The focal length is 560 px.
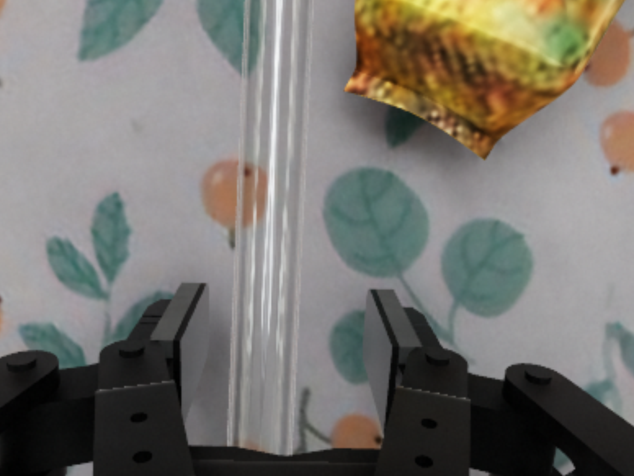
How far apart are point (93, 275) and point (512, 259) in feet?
0.435

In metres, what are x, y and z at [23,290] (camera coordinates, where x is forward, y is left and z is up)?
(0.174, 0.090, -0.016)

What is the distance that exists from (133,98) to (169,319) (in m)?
0.079

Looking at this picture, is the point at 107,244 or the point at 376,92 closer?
the point at 376,92

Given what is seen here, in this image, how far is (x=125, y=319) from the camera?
6.96 inches

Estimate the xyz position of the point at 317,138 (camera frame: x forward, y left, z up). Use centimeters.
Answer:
(17.5, 0.0, 3.1)

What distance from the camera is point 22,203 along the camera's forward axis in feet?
0.565

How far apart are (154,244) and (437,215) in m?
0.090

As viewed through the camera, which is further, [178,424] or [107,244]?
[107,244]

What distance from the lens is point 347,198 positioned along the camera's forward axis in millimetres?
178

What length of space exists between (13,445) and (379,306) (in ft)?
0.272

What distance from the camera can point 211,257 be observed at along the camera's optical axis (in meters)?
0.177

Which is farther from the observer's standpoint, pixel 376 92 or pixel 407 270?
pixel 407 270

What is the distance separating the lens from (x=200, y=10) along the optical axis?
17.2 centimetres

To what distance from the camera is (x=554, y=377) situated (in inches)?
4.31

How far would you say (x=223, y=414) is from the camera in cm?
18.1

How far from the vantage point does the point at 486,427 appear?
0.354ft
